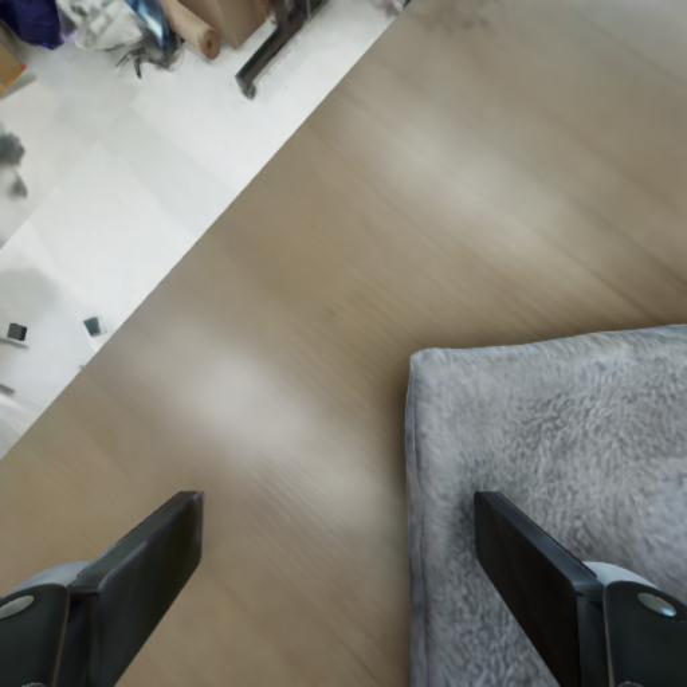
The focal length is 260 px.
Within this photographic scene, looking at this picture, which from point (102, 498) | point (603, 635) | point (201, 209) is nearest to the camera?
point (603, 635)

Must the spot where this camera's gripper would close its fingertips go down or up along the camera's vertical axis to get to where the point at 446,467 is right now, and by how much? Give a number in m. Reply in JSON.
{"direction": "up", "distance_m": 0.017}

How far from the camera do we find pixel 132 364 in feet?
0.378

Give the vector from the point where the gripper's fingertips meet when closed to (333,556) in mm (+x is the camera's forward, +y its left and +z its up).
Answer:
(10, 3, -28)

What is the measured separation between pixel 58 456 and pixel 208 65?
1.304 metres

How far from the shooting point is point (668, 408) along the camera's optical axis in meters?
0.091

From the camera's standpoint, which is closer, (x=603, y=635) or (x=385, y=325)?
(x=603, y=635)

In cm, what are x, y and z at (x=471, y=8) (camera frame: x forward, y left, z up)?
(12.6, -6.1, 15.9)

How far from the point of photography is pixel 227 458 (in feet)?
0.366

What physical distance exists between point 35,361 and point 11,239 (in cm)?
40.8

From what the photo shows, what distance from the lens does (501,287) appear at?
0.379ft

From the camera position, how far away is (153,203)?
85.9cm

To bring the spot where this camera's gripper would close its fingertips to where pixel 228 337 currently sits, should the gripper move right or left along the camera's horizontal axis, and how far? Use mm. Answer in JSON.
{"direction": "left", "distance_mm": 48}

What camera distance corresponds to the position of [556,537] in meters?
0.095

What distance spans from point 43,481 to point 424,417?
15.9 cm

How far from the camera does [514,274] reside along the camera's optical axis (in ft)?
0.380

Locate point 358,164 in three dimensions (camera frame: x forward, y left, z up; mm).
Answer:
(121, -7, 82)

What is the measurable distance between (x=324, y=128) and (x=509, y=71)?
0.090 meters

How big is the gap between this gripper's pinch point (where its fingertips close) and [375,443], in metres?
0.026

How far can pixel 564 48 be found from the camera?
0.124m

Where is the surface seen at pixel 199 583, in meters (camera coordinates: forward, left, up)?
(0.108, 0.059, -0.098)

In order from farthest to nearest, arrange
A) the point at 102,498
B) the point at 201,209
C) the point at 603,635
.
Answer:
1. the point at 201,209
2. the point at 102,498
3. the point at 603,635

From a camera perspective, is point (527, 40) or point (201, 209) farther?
point (201, 209)

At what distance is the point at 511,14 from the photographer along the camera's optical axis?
4.94 inches

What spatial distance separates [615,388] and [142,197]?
3.864ft

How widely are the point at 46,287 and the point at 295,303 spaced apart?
3.883 feet

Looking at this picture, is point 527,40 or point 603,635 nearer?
point 603,635
